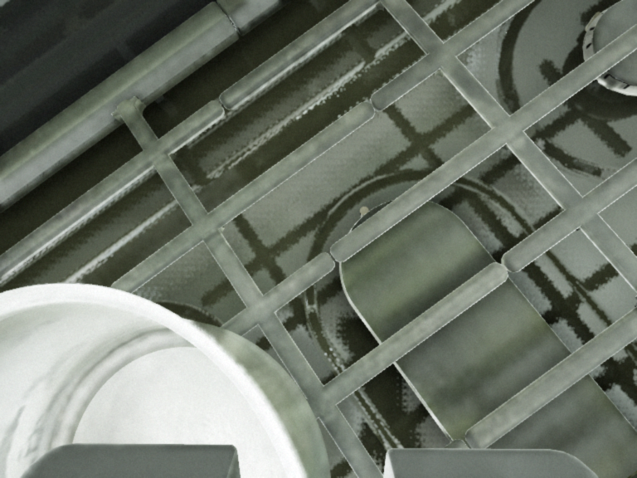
Prompt: which of the stove near (82, 128) and point (624, 339) does the camera see from farther away
Answer in JSON.
Response: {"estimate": "stove near (82, 128)"}

Prompt: I need to know if point (532, 45) is closer than 0.16 meters to the camera. Answer in JSON.
Response: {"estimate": false}

Prompt: Please tell me the depth of point (632, 206) as seen from the camera. Measure in meters. Roughly is fine. Answer in JSON.
Response: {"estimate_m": 0.27}

